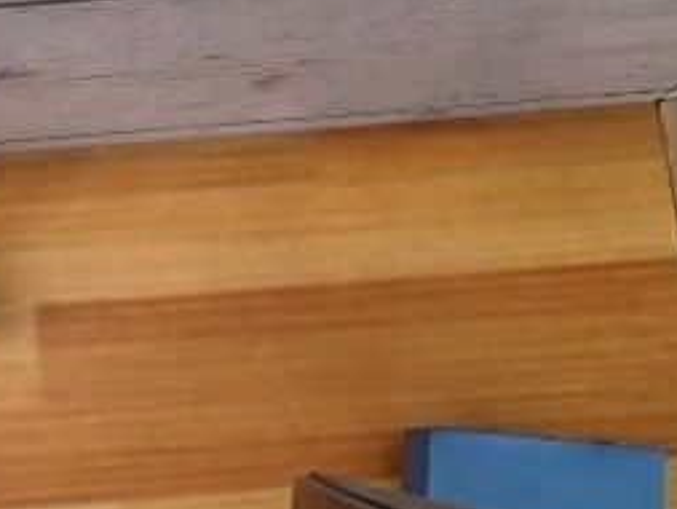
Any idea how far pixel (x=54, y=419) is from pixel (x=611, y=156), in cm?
~18.6 cm
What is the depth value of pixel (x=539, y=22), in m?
Somewhere near 0.281 m.
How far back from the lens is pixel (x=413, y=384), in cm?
Approximately 34.5 cm.
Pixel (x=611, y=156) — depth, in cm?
Pixel (x=611, y=156) sits about 36.7 cm away.
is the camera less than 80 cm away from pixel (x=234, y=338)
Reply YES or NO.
YES
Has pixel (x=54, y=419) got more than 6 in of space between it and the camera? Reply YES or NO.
YES
